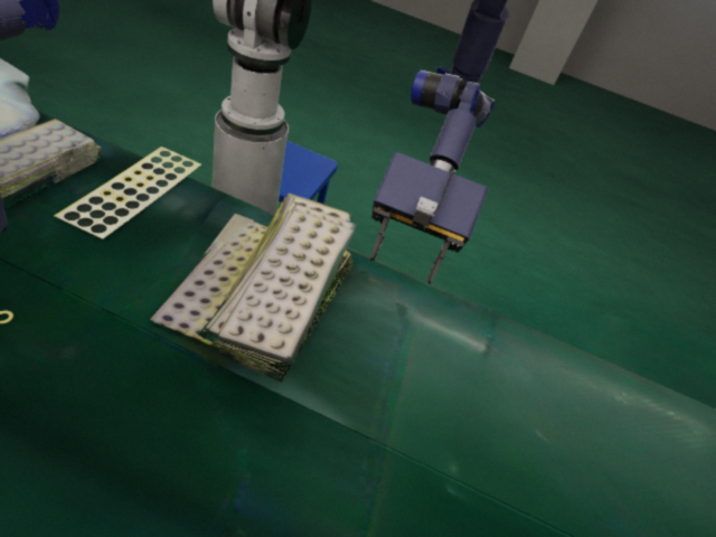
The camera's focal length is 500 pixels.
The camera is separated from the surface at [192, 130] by 247 centimeters.
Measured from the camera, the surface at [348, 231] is 83 centimeters away.
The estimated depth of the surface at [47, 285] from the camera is 78 centimeters.
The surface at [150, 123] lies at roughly 243 centimeters from the camera.
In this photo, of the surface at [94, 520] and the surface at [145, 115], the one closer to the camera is the surface at [94, 520].
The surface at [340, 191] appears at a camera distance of 239 centimeters.
